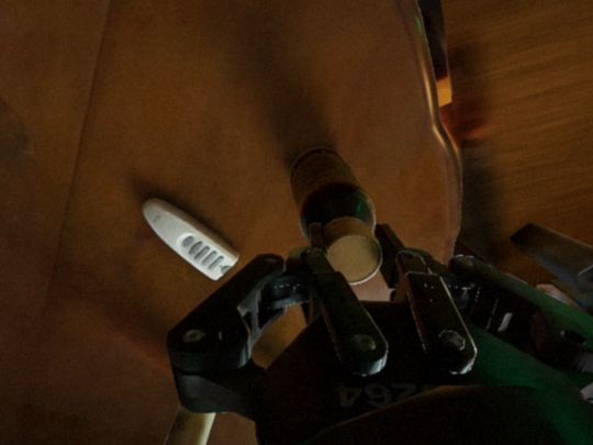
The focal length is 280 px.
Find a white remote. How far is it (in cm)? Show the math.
Location: (174, 219)
Edge pixels: (144, 203), (229, 269)
Apparent span = √((229 − 144)² + (269 − 203)²) = 108 px
Real span ≈ 13.0 cm
Depth = focal length × real span ÷ apparent span = 280 × 13.0 ÷ 108 = 33.7 cm
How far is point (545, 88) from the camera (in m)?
1.01
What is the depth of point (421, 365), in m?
0.07
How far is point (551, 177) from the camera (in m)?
1.15
